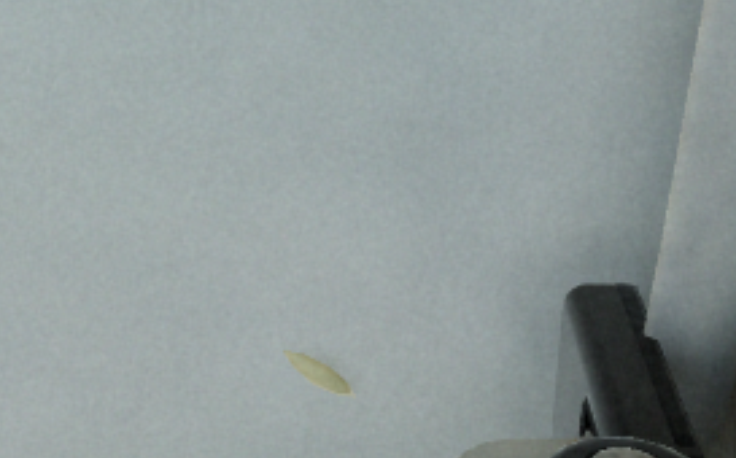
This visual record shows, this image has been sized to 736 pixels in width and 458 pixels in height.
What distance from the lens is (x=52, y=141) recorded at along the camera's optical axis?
17.0 cm

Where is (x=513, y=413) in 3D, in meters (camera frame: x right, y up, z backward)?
(0.016, -0.020, -0.191)

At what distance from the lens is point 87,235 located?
176 mm

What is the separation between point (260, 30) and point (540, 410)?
55mm

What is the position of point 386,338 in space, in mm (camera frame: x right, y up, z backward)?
(2, -11, -185)

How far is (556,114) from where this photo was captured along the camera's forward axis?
16.8 cm

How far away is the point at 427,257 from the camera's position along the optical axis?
0.178 meters

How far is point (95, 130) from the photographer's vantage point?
0.555ft

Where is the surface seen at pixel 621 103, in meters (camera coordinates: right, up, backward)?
(0.024, 0.012, -0.168)

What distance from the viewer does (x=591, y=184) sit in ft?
0.568

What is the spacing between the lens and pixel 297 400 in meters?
0.190

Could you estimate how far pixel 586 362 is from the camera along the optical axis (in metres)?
0.150

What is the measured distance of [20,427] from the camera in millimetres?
192

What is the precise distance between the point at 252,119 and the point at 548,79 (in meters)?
0.028
